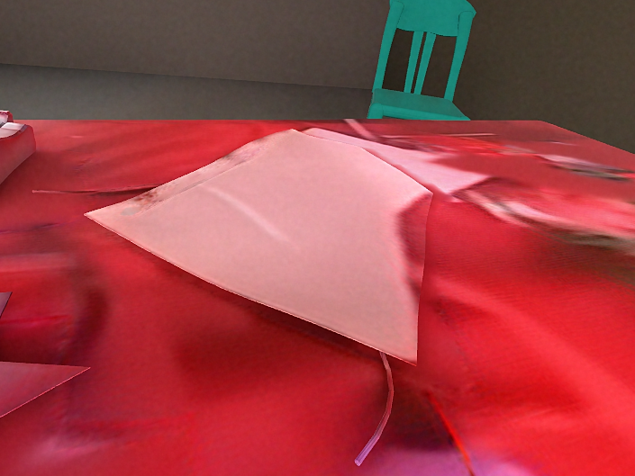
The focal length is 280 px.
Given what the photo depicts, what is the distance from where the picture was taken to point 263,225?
0.182 meters

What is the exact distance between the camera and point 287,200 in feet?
0.691

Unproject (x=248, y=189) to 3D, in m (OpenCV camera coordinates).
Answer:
(-0.053, -0.038, 0.216)

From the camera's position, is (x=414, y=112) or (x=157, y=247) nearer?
(x=157, y=247)

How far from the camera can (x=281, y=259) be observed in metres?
0.159

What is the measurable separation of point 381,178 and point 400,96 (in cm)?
115.0

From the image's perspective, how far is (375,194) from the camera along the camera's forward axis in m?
0.228

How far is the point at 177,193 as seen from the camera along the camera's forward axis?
0.201m

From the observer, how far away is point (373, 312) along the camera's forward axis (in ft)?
0.425

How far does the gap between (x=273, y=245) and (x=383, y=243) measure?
68mm

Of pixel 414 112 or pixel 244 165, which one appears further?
pixel 414 112

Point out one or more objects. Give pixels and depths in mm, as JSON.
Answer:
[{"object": "thin curved strand", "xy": [382, 424], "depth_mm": 98}, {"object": "pink paper", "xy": [247, 211], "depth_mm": 192}]

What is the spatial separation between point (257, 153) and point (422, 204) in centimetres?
16.0

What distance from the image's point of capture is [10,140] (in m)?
0.192

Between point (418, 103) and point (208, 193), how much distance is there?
1.169 m

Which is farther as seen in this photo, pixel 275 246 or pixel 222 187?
pixel 222 187

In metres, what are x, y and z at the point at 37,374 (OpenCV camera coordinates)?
(-0.084, 0.041, 0.088)

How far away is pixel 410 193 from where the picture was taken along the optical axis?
23.6 cm
